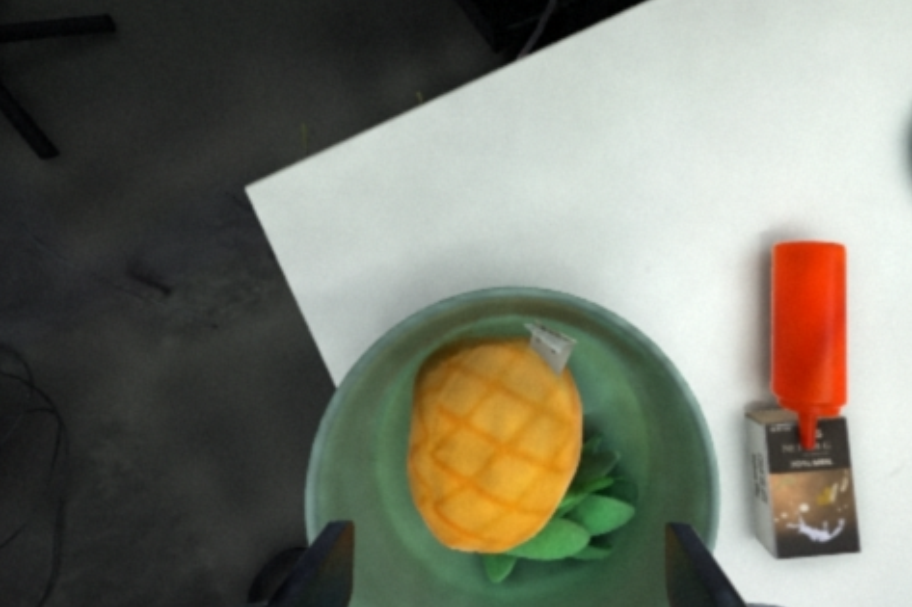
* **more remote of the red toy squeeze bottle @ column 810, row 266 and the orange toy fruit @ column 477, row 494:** The red toy squeeze bottle.
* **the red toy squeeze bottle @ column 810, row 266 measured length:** 11 cm.
